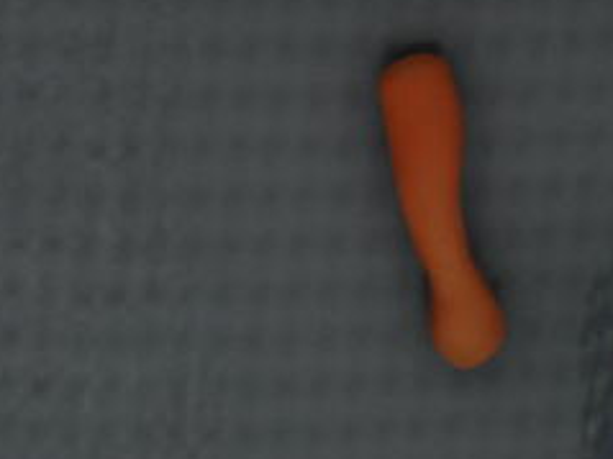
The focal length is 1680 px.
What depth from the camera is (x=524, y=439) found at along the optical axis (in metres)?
0.39

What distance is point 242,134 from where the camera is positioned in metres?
0.37

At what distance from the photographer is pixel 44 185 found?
370 millimetres

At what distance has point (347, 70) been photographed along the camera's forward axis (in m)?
0.37

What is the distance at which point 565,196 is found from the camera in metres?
0.38

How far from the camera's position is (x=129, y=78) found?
1.193 ft

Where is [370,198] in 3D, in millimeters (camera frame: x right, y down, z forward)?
(14, -7, 375)

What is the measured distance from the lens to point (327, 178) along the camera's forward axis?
0.37 metres

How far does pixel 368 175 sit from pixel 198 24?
0.05 metres

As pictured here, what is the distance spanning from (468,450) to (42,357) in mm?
101

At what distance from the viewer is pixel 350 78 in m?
0.37

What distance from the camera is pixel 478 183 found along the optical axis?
37.6 centimetres

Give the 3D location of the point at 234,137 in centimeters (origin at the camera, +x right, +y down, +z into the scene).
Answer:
(-1.6, -2.0, 36.9)

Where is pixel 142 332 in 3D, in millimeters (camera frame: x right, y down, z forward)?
(-37, 23, 381)
